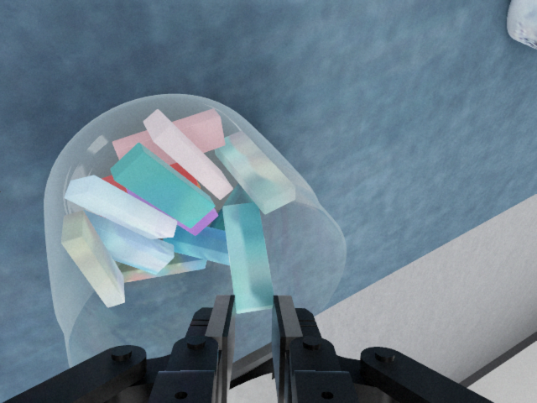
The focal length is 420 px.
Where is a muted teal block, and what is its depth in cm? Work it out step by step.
Pixel: (243, 236)
Edges: (229, 261), (267, 256)
Apparent size = √((267 − 229)² + (261 − 256)²) = 38 px
Physical size ≈ 1.5 cm
Distance = focal length × physical size / apparent size = 420 × 1.5 / 38 = 16.6 cm
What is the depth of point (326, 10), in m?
0.169
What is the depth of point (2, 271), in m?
0.174
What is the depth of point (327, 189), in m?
0.241
